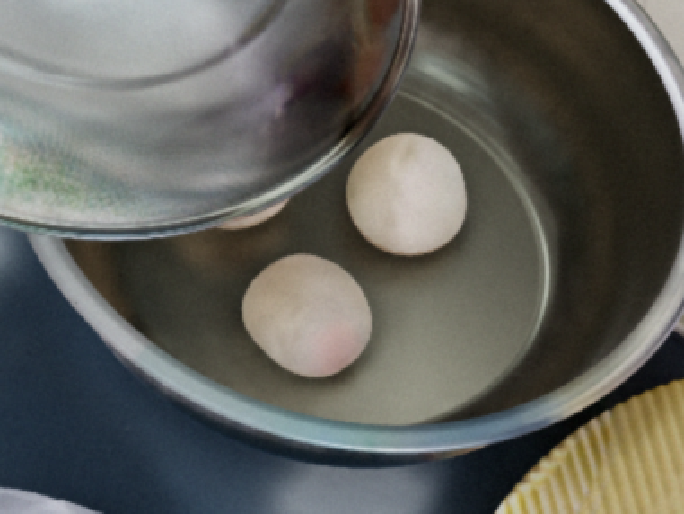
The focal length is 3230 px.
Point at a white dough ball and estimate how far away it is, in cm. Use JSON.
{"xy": [318, 304], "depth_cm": 157.0}
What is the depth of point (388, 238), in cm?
161.7
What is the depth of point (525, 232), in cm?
165.4
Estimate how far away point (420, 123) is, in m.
1.69
